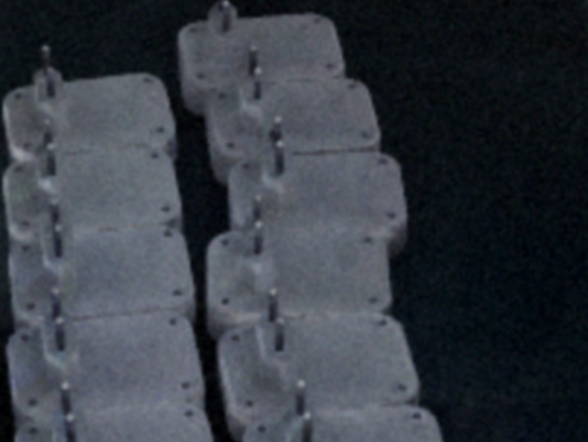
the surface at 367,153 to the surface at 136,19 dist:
19.3 centimetres
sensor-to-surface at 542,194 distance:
107.5 centimetres
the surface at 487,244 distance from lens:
104.5 centimetres
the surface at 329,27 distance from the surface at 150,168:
15.1 centimetres
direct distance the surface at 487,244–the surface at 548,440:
13.3 centimetres
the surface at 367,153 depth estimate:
106.4 centimetres
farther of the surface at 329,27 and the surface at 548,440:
the surface at 329,27
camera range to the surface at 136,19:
118.7 centimetres
